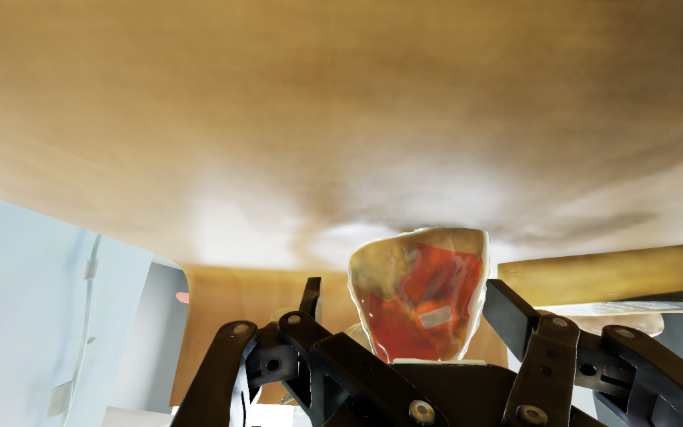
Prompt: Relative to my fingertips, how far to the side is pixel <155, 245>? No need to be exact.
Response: The horizontal offset in the image from the tool tip to pixel <155, 245> is 16 cm left.

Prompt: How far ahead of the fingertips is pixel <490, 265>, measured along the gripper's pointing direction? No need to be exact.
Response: Pixel <490, 265> lies ahead of the gripper tips, along the gripper axis, by 4 cm.

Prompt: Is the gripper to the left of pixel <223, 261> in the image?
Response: Nope

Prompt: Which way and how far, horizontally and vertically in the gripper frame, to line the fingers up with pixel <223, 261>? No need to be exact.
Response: To line the gripper up with pixel <223, 261> in its own frame, it should move 14 cm left and 2 cm down.

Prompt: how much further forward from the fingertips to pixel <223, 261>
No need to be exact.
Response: Counting only the direction the gripper points, pixel <223, 261> is ahead of the jaw tips by 9 cm.

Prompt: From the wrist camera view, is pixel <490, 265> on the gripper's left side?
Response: Nope

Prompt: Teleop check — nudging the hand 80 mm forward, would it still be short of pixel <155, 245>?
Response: Nope

